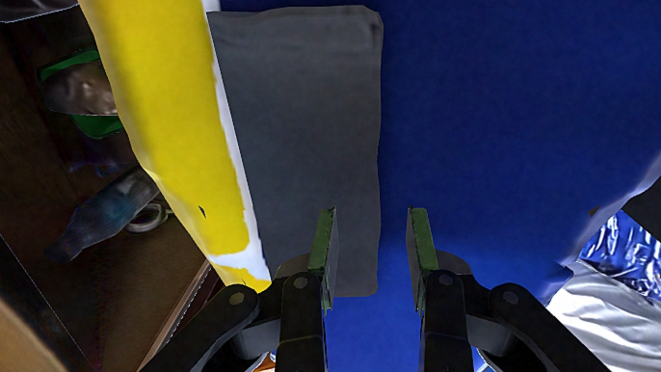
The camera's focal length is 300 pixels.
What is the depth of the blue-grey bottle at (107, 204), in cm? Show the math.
Actual span ≈ 6.5 cm
Endpoints: (98, 191), (124, 226)
Span in the image = √((124 − 98)² + (226 − 191)²) = 44 px
Distance from the camera = focal length × actual span / span in the image = 300 × 6.5 / 44 = 44.3 cm
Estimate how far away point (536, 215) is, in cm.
19.3
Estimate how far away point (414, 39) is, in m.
0.14
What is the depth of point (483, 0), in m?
0.13
